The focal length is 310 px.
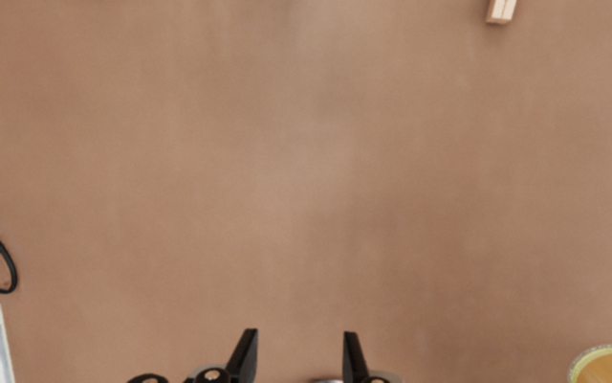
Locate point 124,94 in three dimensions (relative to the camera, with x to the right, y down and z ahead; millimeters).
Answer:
(-174, -93, 297)

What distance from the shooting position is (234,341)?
345 millimetres

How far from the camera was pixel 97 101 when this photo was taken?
0.990 feet

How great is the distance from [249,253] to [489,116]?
25.4 cm

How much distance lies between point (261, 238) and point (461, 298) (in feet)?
0.67

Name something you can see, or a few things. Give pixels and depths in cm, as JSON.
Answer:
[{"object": "light wooden stick", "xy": [503, 15], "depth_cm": 23.3}]

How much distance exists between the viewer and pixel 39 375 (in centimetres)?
39.3

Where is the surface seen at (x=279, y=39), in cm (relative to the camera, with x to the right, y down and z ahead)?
(-2.3, -13.1, 26.8)

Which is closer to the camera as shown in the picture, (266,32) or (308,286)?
(266,32)

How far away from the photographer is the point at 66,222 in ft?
1.11

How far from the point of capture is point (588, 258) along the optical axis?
277mm

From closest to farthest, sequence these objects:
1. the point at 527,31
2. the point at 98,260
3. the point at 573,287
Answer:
1. the point at 527,31
2. the point at 573,287
3. the point at 98,260

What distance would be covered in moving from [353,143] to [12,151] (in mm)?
354

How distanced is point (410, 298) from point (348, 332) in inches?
7.45

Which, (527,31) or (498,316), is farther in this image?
(498,316)

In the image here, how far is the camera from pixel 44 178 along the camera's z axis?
12.92 inches

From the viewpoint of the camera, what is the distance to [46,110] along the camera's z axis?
0.31 metres

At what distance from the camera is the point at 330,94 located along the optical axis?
273mm
